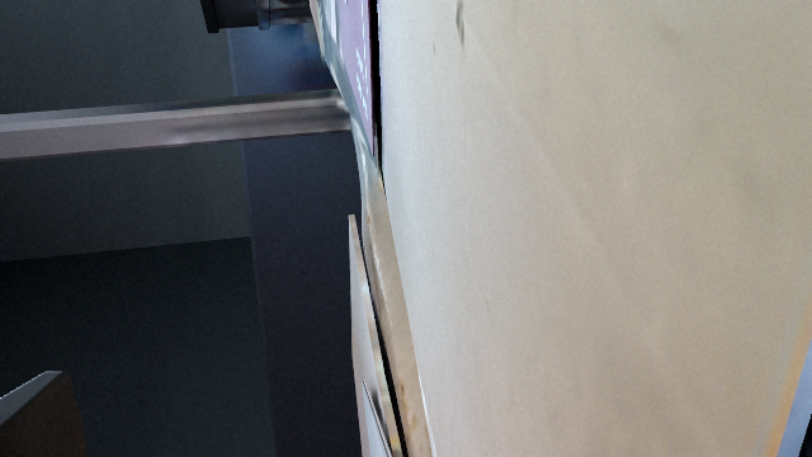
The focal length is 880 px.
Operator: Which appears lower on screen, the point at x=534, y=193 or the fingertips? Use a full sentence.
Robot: In the picture, the fingertips appear lower than the point at x=534, y=193.
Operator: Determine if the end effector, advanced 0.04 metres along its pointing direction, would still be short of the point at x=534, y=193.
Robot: Yes
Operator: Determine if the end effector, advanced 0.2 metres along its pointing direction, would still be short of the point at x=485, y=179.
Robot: No
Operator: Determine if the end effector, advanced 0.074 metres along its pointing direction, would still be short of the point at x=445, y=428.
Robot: Yes
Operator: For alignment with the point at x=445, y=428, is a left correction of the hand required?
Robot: No
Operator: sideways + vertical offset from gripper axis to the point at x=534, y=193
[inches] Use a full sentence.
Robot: The sideways and vertical offset from the gripper's axis to the point at x=534, y=193 is 1.1 inches right and 0.4 inches down.
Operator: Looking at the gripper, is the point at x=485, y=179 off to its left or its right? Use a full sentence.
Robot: Relative to my fingers, the point at x=485, y=179 is on my right.
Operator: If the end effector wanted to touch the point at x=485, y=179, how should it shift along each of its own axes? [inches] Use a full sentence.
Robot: In the end effector's own frame, reaching the point at x=485, y=179 takes a move of 0.9 inches right, 1.3 inches down and 4.9 inches forward.
